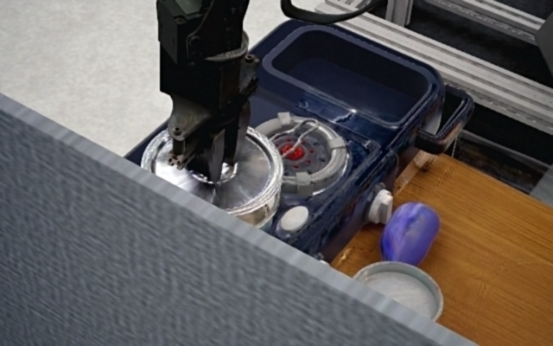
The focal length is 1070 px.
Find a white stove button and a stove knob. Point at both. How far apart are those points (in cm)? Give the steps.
White stove button: pixel (287, 225), depth ≈ 80.4 cm
Stove knob: pixel (384, 196), depth ≈ 85.1 cm
Offset across the image ≈ 8.0 cm
Depth offset = 85.1 − 80.4 = 4.7 cm
Total distance = √(offset across the image² + depth offset²) = √(8.0² + 4.7²) = 9.3 cm
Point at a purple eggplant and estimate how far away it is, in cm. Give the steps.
Pixel: (409, 233)
Edge pixels: (386, 223), (430, 246)
Size in the image = √((430 − 386)² + (246 − 223)²) = 50 px
Real size ≈ 3.8 cm
Distance from the camera = focal length × real size / size in the image = 1070 × 3.8 / 50 = 81.3 cm
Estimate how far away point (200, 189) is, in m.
0.743
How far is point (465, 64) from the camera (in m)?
1.035
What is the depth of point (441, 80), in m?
0.947
